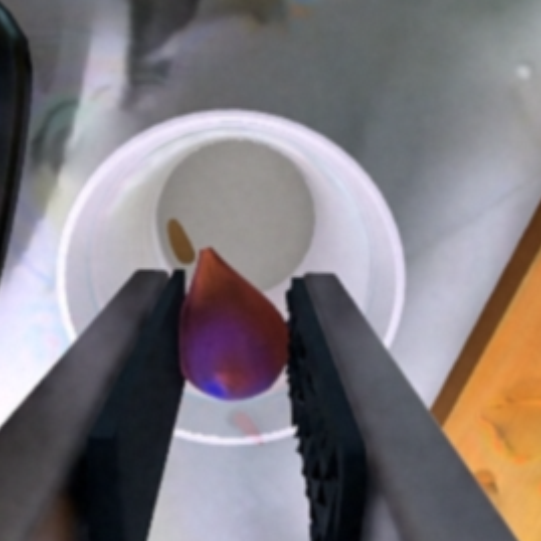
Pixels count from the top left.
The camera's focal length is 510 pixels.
**Before I pick it up, is the small whole purple shallot near (x=228, y=354) wider than 2 in?**
no

**What's the depth of the small whole purple shallot near (x=228, y=354) in this frame?**
3.2 in

